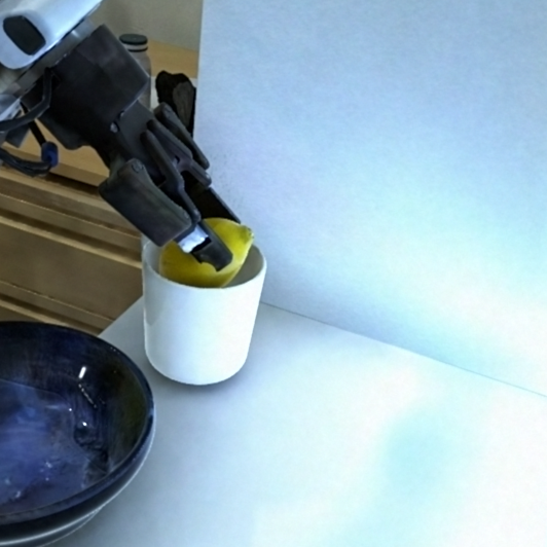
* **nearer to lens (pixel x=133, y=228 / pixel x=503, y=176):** pixel x=503, y=176
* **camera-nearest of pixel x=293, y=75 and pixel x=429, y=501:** pixel x=429, y=501
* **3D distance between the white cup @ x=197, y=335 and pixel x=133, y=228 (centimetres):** 46
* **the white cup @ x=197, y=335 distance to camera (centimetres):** 59
